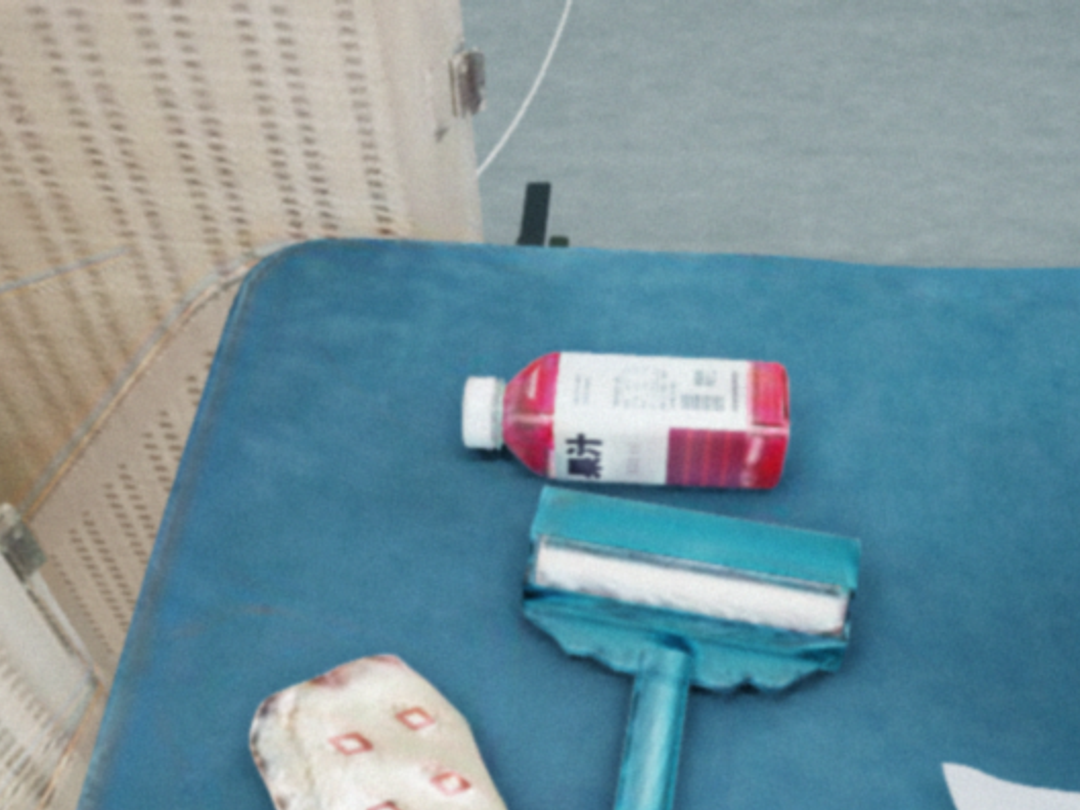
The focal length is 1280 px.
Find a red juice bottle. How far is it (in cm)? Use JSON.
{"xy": [618, 434], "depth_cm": 70.0}
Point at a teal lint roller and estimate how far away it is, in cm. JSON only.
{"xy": [602, 581], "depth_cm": 65.8}
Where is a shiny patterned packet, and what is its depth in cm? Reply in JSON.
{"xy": [408, 790], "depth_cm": 59.4}
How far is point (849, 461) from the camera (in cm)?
75.1
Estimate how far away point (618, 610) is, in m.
0.657
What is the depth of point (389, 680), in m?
0.623
